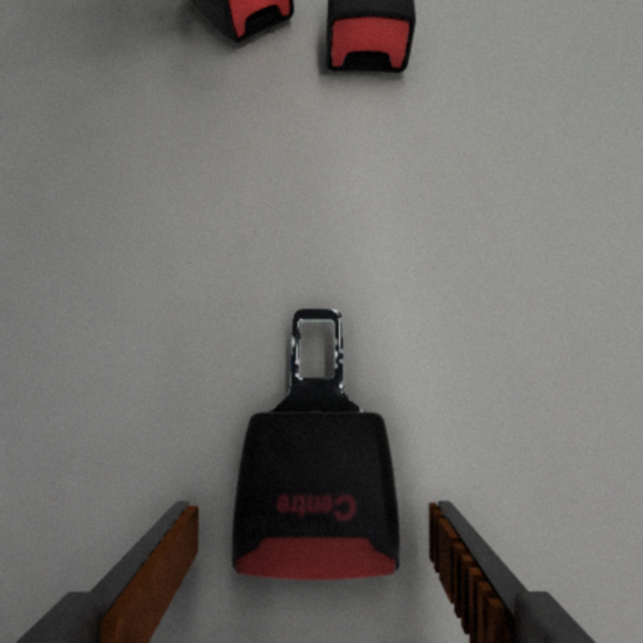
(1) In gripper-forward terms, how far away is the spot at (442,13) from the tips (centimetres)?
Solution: roughly 12.7 centimeters
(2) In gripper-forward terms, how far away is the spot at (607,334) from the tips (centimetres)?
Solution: roughly 4.4 centimeters
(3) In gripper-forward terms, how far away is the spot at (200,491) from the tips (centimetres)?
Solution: roughly 2.4 centimeters
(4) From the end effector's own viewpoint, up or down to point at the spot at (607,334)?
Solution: up
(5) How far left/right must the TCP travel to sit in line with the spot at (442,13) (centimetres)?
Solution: right: 8.8 centimeters
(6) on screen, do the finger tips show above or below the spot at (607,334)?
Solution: below
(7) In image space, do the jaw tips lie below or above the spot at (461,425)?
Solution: below
